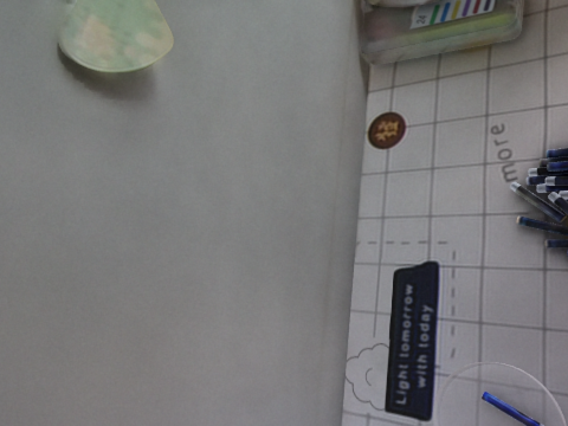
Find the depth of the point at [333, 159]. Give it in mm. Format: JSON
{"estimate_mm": 498}

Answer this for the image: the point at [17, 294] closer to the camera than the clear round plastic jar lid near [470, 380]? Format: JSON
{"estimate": true}

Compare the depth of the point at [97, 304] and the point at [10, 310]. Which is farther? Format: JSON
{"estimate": "point at [97, 304]"}

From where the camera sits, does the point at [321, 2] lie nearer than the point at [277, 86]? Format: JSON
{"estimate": false}

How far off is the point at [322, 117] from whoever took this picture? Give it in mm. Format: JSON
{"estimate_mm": 484}

